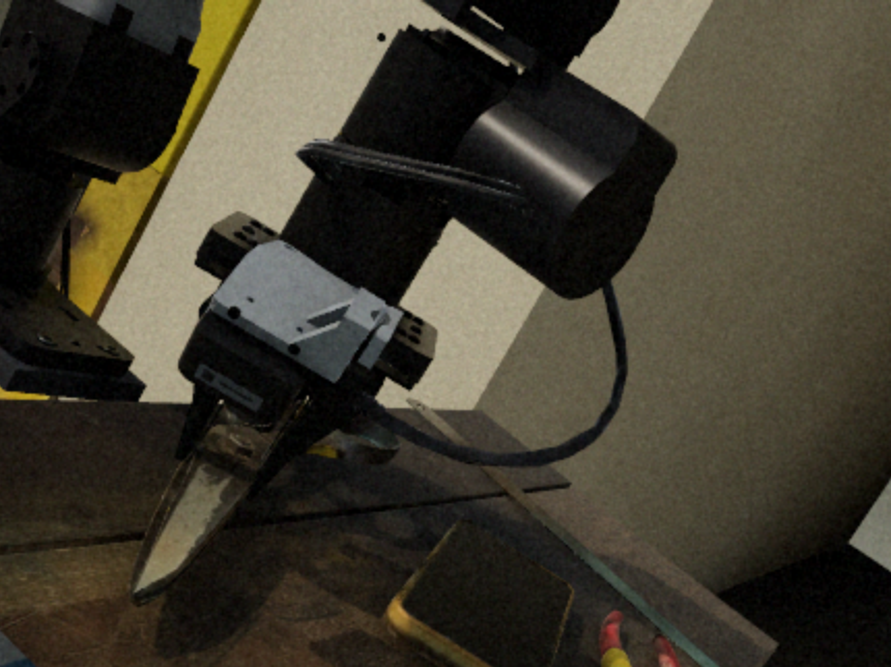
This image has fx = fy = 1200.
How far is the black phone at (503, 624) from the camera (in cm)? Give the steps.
Physical size ≈ 7.7 cm
Edge pixels: (417, 569), (555, 658)
Size in the image = √((555 - 417)² + (658 - 569)²) = 164 px
Depth = focal length × physical size / size in the image = 1200 × 7.7 / 164 = 56.3 cm
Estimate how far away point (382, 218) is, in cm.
47.6
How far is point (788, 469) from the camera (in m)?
2.386
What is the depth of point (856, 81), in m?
1.365
